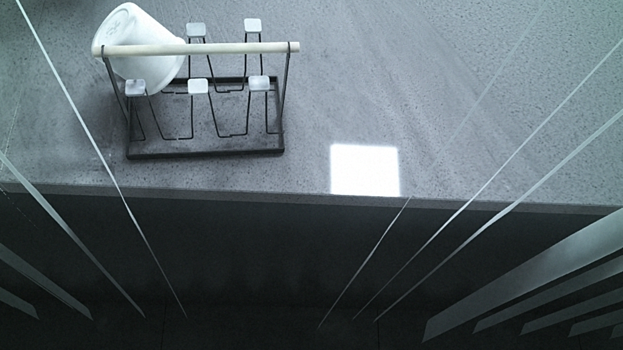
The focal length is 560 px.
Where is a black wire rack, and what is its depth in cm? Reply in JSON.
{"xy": [202, 83], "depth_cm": 69.2}
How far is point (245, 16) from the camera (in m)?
0.935
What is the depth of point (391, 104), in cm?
89.3
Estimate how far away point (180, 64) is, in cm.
75.0
